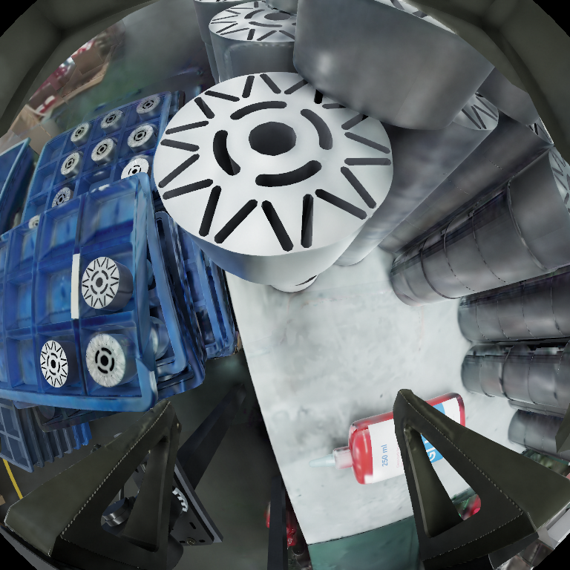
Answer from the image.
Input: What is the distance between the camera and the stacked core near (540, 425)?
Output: 215 mm.
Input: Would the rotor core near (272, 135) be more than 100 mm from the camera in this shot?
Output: No.
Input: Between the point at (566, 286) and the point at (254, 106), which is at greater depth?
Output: The point at (566, 286).
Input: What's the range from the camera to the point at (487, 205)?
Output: 142 mm.
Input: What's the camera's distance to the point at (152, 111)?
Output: 532 mm.
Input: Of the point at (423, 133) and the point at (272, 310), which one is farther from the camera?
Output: The point at (272, 310).
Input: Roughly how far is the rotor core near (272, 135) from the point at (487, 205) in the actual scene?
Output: 165 mm.
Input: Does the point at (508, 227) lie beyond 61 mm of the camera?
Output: Yes.
